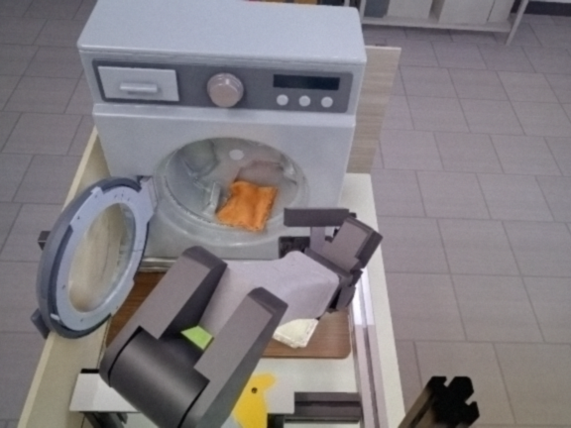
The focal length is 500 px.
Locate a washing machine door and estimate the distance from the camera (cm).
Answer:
(104, 259), 76.0 cm

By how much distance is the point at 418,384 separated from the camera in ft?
5.80

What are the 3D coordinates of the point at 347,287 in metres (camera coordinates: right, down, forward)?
(0.073, 0.087, 0.591)

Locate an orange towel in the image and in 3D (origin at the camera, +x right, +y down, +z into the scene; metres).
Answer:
[242,202], at (-0.082, -0.022, 0.962)

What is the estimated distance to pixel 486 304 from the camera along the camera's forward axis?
199.5cm

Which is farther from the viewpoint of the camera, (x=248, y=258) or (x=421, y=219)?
(x=421, y=219)

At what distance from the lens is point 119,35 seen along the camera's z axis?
667mm

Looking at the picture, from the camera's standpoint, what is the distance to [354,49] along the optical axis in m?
0.68

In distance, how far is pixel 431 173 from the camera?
2.47 metres

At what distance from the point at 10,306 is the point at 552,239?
7.402ft

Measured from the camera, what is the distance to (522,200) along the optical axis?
237.9 centimetres

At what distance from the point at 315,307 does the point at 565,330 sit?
1791 mm

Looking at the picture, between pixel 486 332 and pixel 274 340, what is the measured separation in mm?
1295

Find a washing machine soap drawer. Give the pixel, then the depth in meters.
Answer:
(136,80), 0.682 meters

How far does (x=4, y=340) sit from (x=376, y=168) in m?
1.72

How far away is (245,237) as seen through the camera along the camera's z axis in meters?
0.95

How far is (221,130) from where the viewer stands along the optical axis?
28.90 inches

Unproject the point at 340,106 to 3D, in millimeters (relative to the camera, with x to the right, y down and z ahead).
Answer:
(79, -154, 719)

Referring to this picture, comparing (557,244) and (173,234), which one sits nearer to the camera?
(173,234)

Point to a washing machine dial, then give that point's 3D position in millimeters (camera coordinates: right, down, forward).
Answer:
(231, 91), at (-72, -164, 678)

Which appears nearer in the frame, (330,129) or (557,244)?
(330,129)
